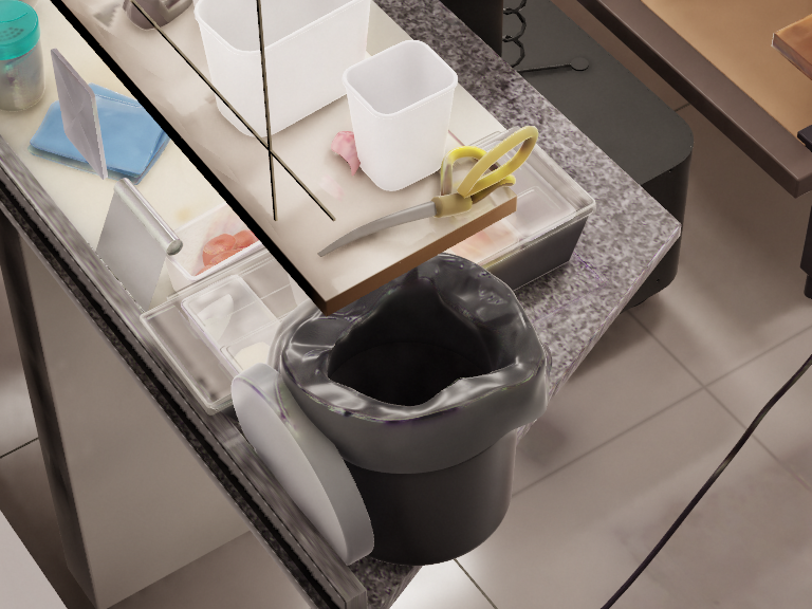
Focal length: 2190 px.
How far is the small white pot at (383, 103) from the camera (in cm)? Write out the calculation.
Physical span ~ 11.6 cm
Opposite edges: (393, 46), (420, 179)
Apparent span = sqrt((420 - 393)**2 + (179 - 46)**2) = 136 px
Depth = focal length * physical span / apparent span = 2190 * 11.6 / 136 = 186.8 cm
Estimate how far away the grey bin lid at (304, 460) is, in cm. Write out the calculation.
Physical span ~ 21.4 cm
Opposite edges: (238, 374), (372, 549)
Apparent span = sqrt((372 - 238)**2 + (549 - 374)**2) = 220 px
Depth = focal length * physical span / apparent span = 2190 * 21.4 / 220 = 213.0 cm
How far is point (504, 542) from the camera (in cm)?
332.4
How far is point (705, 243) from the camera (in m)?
3.699
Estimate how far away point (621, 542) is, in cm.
331.2
